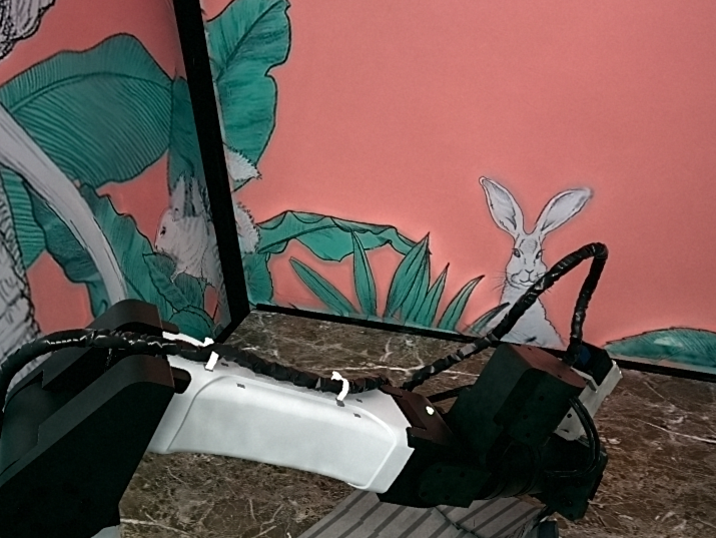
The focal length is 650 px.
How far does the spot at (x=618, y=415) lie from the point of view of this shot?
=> 930 mm
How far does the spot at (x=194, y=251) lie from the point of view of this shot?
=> 1140 mm
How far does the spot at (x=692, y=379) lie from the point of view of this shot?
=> 1007 mm
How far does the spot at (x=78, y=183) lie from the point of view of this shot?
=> 861 mm
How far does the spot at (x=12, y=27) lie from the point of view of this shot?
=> 741 mm
